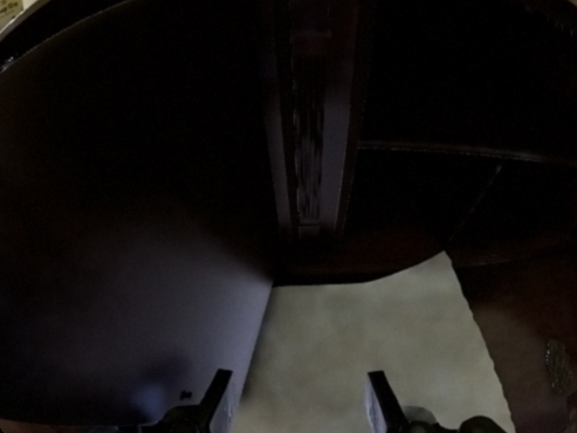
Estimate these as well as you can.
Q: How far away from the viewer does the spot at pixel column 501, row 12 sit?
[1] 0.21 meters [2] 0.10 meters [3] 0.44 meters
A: 1
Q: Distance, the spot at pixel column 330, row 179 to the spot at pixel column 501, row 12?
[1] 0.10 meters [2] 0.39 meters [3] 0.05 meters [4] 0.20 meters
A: 2
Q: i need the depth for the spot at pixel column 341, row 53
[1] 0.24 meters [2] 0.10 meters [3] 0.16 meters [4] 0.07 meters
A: 2
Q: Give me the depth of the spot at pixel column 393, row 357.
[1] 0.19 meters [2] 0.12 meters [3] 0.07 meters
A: 1
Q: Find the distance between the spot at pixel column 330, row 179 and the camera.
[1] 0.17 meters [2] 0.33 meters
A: 1
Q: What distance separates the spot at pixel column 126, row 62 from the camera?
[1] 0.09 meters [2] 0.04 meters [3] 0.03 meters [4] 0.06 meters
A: 2
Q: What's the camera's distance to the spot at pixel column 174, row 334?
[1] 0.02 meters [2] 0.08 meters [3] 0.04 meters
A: 2
